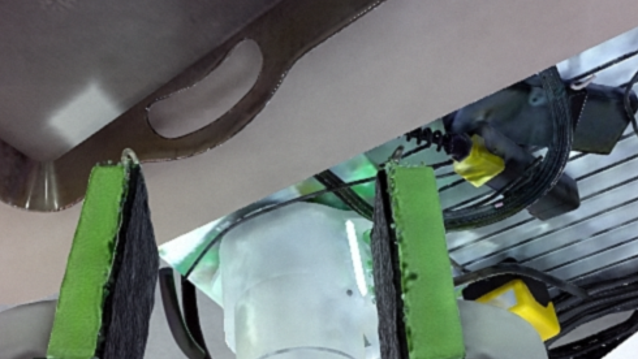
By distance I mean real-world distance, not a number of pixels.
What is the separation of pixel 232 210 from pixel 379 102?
13.0cm

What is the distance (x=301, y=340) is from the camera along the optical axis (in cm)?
64.0

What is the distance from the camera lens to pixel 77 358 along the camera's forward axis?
10.0 centimetres

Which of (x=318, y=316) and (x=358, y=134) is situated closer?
(x=358, y=134)

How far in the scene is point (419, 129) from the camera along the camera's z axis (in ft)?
2.086

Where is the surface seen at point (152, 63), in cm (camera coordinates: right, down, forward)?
(-9.2, -6.4, 43.8)

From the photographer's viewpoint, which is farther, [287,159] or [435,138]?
[435,138]

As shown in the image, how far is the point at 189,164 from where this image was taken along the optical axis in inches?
19.77

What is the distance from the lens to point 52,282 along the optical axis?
1.901 ft

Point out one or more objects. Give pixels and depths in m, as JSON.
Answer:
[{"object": "handheld enabling switch", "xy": [471, 159], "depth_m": 0.643}]

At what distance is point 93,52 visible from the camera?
43.0cm

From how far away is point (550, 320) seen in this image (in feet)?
2.657

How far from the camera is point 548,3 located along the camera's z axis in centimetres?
43.3

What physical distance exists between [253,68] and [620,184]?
0.459m

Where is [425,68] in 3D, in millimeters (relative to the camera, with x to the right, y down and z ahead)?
(61, -64, 459)

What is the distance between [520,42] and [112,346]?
0.385 m

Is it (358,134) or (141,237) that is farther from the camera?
(358,134)

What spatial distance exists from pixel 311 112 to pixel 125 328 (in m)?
0.370
